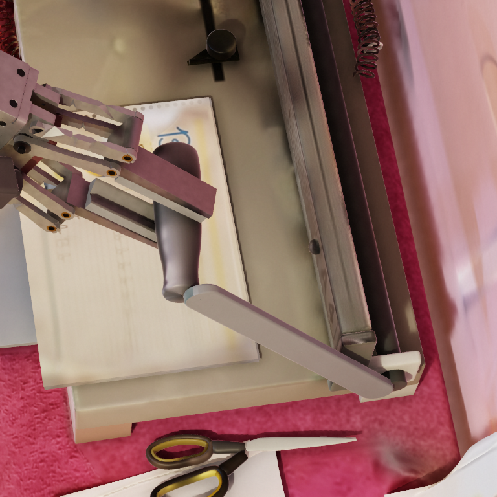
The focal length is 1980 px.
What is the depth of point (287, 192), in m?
1.422
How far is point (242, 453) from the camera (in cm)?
137.6
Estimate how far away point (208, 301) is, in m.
1.166
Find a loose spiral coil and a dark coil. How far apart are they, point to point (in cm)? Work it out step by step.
Loose spiral coil: at (7, 44), depth ≈ 152.8 cm
Dark coil: at (370, 60), depth ≈ 145.9 cm
Gap across the image ≈ 27.7 cm
Depth gap = 152.8 - 145.9 = 6.9 cm
Total distance = sqrt(gap across the image^2 + depth gap^2) = sqrt(27.7^2 + 6.9^2) = 28.5 cm
